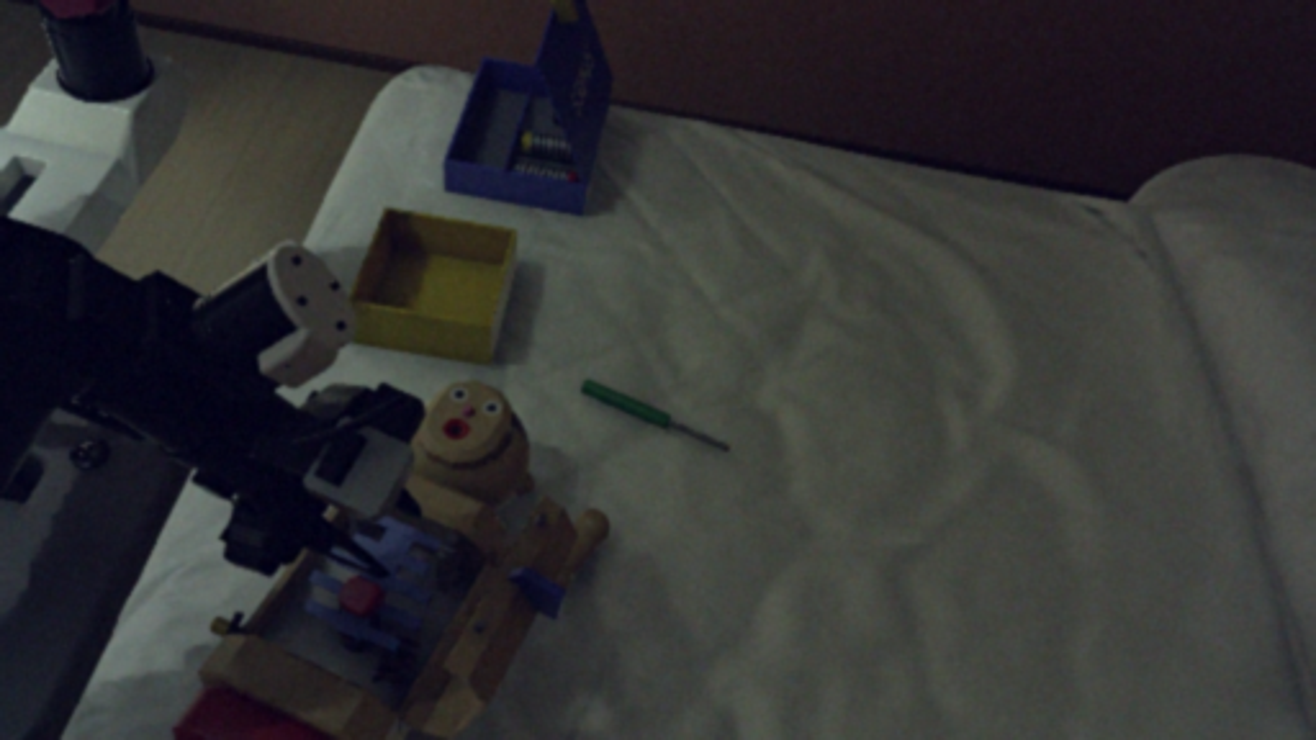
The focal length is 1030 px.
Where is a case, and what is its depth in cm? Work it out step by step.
Pixel: (523, 96)
Edge pixels: (472, 86), (606, 117)
Span in pixels = sqrt((606 - 472)^2 + (117 - 86)^2) = 138 px
Actual span ≈ 16.0 cm
Depth = focal length * actual span / span in pixels = 1030 * 16.0 / 138 = 119.4 cm
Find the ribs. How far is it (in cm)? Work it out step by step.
Pixel: (358, 594)
Edge pixels: (349, 634), (403, 524)
Span in pixels = sqrt((403 - 349)^2 + (634 - 524)^2) = 123 px
Actual span ≈ 8.4 cm
Depth = focal length * actual span / span in pixels = 1030 * 8.4 / 123 = 70.3 cm
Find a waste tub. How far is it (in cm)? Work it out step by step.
Pixel: (440, 263)
Edge pixels: (357, 273), (508, 299)
Span in pixels = sqrt((508 - 357)^2 + (299 - 273)^2) = 153 px
Actual span ≈ 13.8 cm
Depth = focal length * actual span / span in pixels = 1030 * 13.8 / 153 = 92.9 cm
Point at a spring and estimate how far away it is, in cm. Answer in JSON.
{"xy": [541, 142], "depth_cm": 113.2}
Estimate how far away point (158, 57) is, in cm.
107.6
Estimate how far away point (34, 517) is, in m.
1.149
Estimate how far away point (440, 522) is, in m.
0.759
